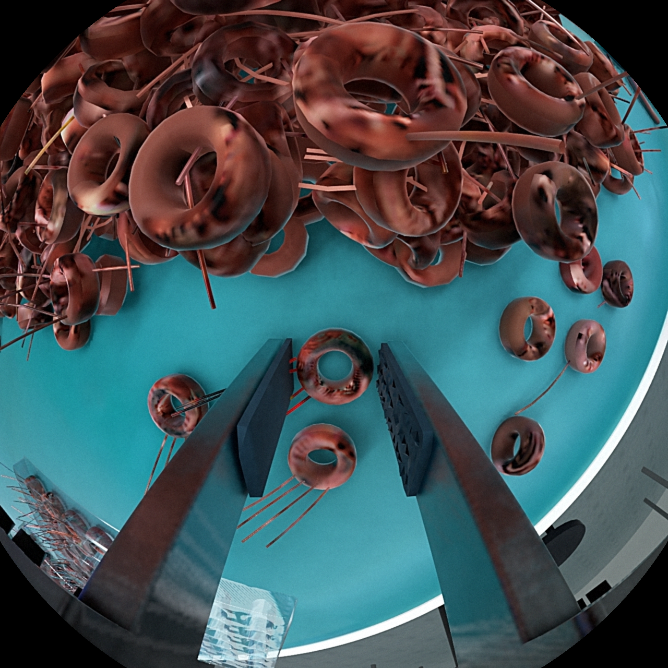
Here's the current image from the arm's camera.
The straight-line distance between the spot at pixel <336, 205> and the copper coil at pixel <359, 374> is 5.3 cm.
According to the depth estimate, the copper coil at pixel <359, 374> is 8.9 cm from the camera.
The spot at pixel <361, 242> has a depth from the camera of 7.6 cm.
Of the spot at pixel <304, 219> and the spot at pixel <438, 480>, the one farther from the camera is the spot at pixel <304, 219>.
